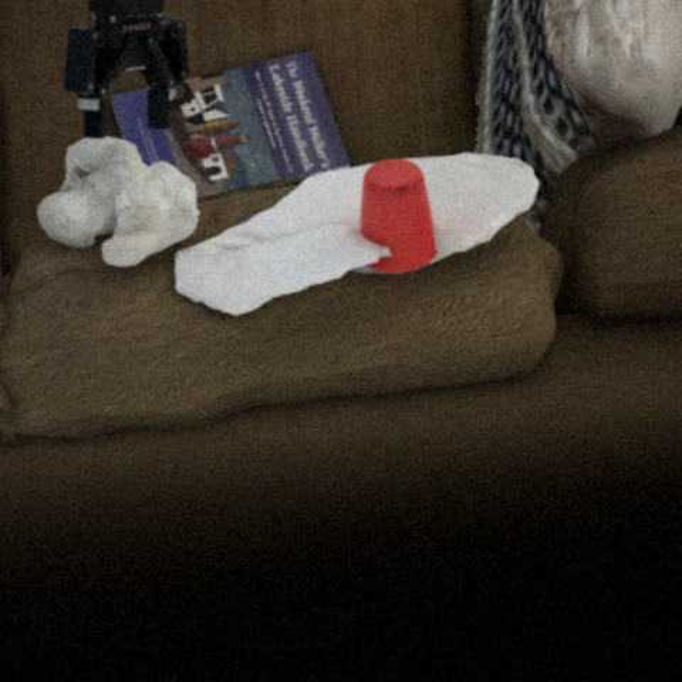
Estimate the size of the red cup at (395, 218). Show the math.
Actual size ≈ 10.5 cm
Edges: (388, 159), (402, 272)
Size in the image = √((402 − 388)² + (272 − 159)²) = 114 px
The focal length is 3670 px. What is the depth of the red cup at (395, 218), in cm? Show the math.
Depth = focal length × actual size / size in the image = 3670 × 10.5 / 114 = 338.0 cm
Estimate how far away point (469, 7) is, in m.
4.07
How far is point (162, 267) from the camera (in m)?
3.42
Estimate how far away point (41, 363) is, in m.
3.37
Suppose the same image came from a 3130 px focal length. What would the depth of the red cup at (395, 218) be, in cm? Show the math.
Depth = focal length × actual size / size in the image = 3130 × 10.5 / 114 = 288.3 cm
